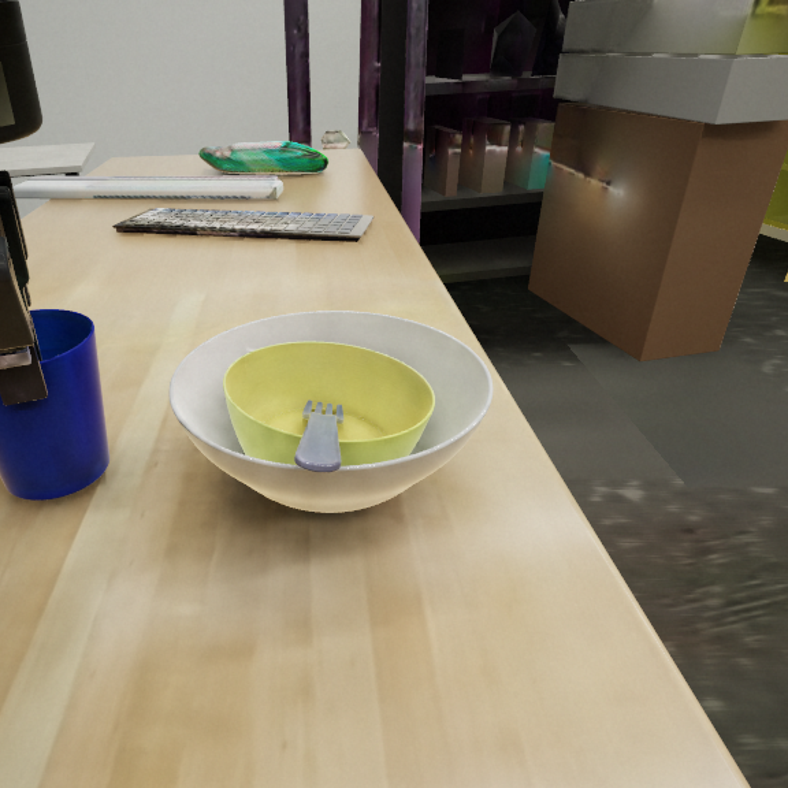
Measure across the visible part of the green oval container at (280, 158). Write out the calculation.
Actual size ≈ 25.6 cm
Edges: (201, 158), (327, 158)
Size in pixels = 327 − 201 = 126 px
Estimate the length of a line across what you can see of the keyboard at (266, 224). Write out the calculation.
Actual size ≈ 35.6 cm
Edges: (123, 220), (366, 228)
Size in pixels = √((366 − 123)² + (228 − 220)²) = 243 px
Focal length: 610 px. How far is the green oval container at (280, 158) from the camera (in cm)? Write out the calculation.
Depth = focal length × actual size ÷ size in pixels = 610 × 25.6 ÷ 126 = 123.9 cm
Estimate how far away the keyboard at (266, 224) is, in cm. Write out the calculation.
Depth = focal length × actual size ÷ size in pixels = 610 × 35.6 ÷ 243 = 89.4 cm
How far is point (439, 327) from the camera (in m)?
0.57
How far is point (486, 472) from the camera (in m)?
0.38
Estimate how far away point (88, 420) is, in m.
0.36
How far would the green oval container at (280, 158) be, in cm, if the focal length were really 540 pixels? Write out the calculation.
Depth = focal length × actual size ÷ size in pixels = 540 × 25.6 ÷ 126 = 109.7 cm
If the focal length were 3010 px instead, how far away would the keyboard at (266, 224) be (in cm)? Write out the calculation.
Depth = focal length × actual size ÷ size in pixels = 3010 × 35.6 ÷ 243 = 441.0 cm
